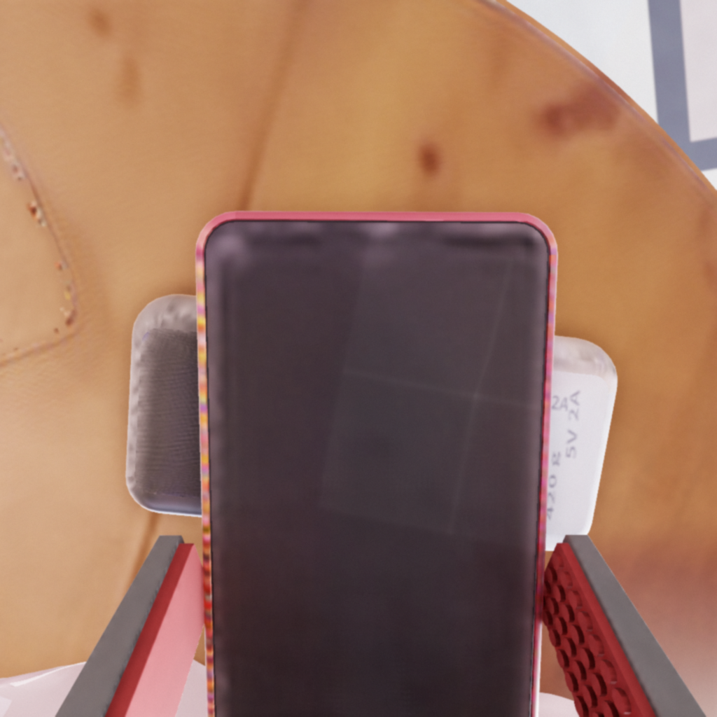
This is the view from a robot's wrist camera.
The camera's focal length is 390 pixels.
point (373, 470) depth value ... 85 millimeters
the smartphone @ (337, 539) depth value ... 86 millimeters
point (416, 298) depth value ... 82 millimeters
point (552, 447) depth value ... 117 millimeters
